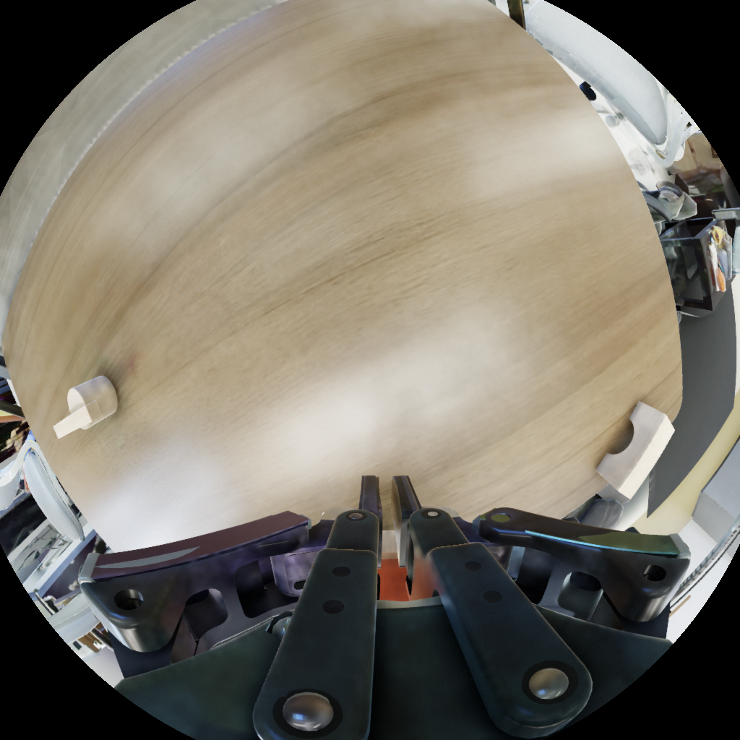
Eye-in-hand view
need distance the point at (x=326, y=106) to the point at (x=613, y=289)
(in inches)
7.5 in
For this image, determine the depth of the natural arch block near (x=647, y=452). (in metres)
0.116 m
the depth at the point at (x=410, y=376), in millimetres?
134 mm
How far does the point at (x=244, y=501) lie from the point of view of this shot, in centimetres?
15.6 cm
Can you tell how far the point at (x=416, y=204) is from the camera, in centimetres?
11.4 cm
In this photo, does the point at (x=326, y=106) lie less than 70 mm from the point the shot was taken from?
no
